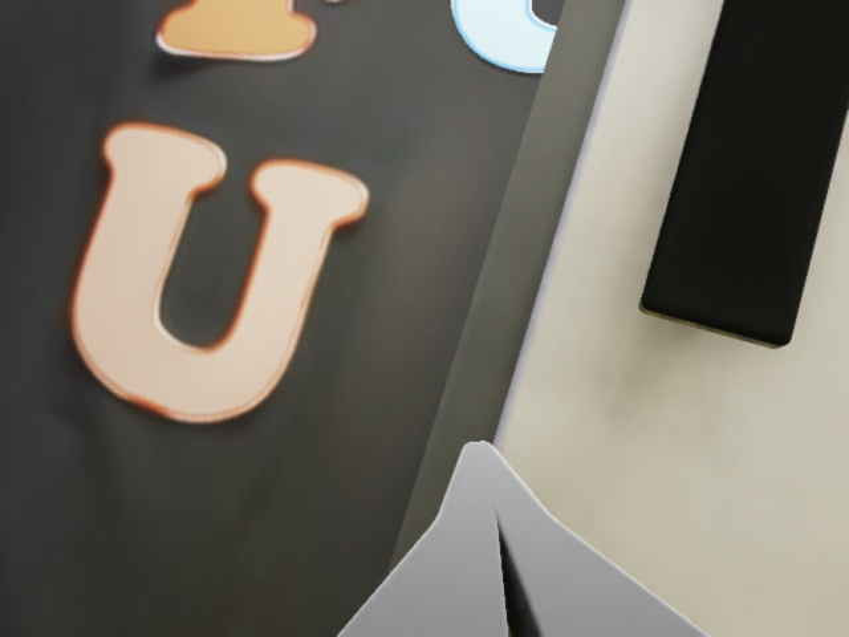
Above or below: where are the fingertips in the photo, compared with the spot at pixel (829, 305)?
below
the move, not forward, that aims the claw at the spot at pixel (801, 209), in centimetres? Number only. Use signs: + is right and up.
6.8, 3.3
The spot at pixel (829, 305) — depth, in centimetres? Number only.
18.4
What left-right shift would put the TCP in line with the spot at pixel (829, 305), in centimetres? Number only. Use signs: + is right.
9.0
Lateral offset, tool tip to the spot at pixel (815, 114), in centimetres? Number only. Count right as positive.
7.3
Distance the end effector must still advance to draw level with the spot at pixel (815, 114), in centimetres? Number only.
5.5
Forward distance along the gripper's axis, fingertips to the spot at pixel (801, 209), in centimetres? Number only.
4.2
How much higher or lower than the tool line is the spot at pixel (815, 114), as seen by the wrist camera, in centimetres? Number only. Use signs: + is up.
4.9
